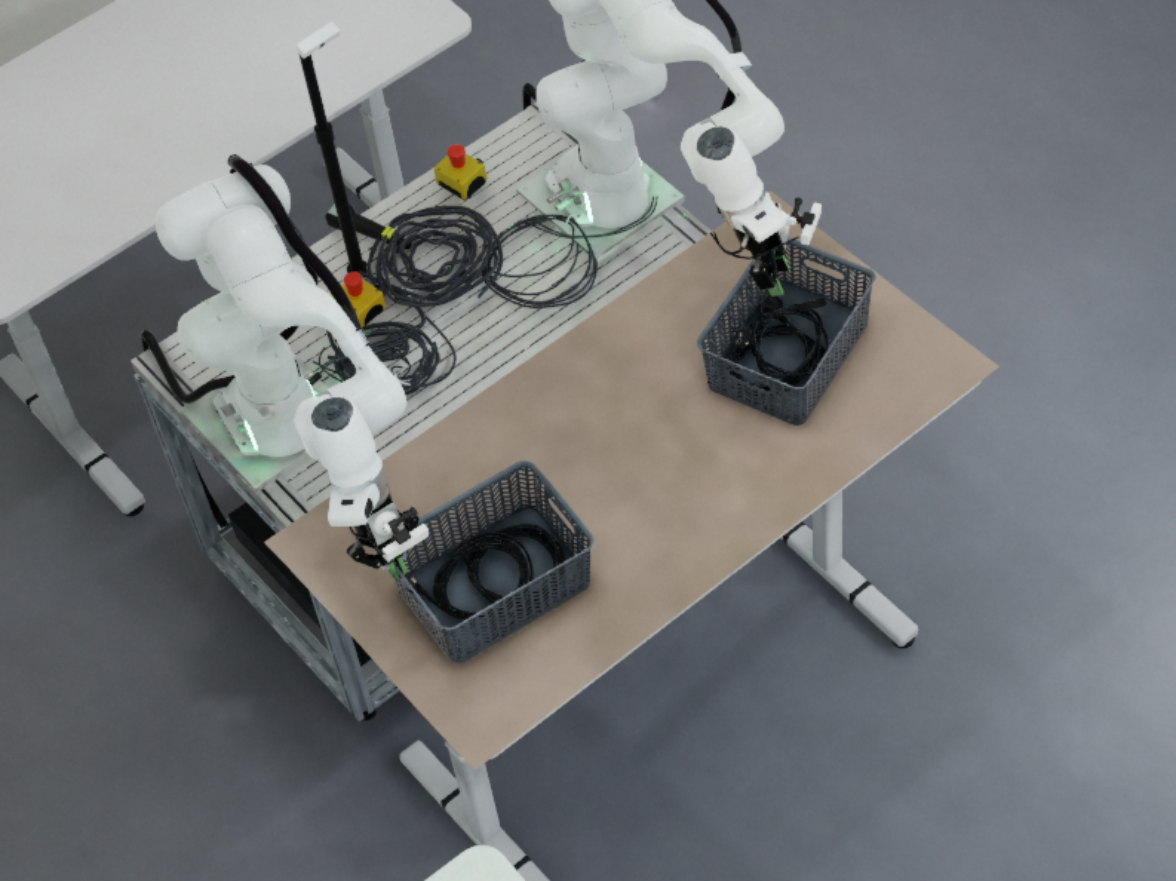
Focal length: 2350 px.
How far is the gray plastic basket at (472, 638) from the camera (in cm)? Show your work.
Real span: about 31.9 cm
Edges: (410, 609), (573, 511)
Span in pixels = sqrt((573 - 410)^2 + (609 - 511)^2) = 190 px
Depth = focal length * real span / span in pixels = 2350 * 31.9 / 190 = 394.6 cm
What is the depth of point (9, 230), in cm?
470.1
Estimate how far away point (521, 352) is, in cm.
456.4
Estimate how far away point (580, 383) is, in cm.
433.0
